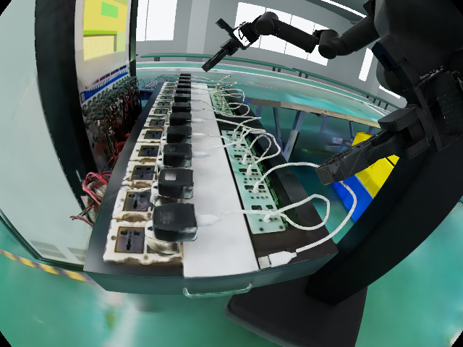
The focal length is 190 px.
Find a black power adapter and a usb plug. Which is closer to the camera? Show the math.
Black power adapter: at (167, 229), depth ≈ 19.0 cm
Usb plug: at (213, 218), depth ≈ 22.4 cm
Depths: 19.0 < 22.4
Closer to the camera: black power adapter
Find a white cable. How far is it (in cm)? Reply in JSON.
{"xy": [306, 248], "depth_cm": 19.0}
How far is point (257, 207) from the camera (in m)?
0.324
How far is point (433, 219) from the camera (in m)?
0.265
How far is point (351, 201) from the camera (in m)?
1.379
